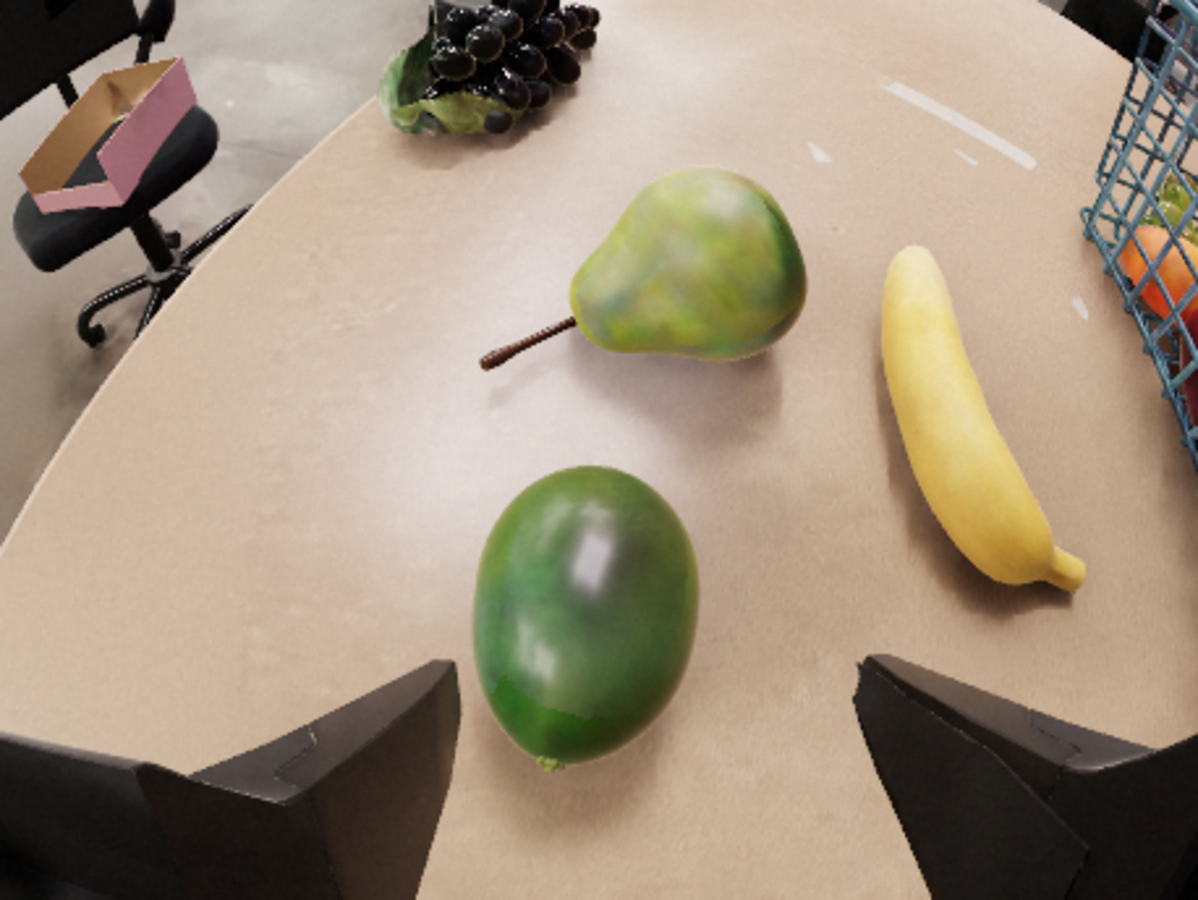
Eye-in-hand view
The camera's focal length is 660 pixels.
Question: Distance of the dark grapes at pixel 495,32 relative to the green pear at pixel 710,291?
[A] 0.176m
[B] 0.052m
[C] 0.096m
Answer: [A]

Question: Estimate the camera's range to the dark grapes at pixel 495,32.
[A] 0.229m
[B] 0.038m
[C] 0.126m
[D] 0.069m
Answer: [A]

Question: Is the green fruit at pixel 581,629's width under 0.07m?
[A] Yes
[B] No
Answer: [A]

